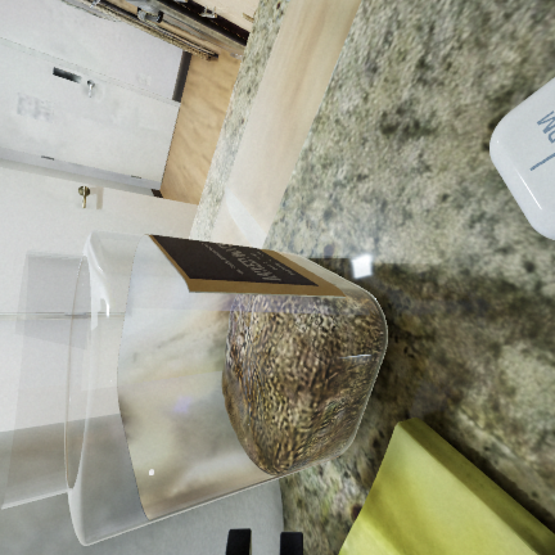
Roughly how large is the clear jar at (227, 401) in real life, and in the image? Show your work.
Physical size ~ 16.4 cm
Endpoints: (10, 377), (362, 417)
Size in the image = sqrt((362 - 10)**2 + (417 - 377)**2) = 354 px
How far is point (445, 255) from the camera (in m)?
0.171
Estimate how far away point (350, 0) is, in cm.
37.3
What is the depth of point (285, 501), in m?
0.260
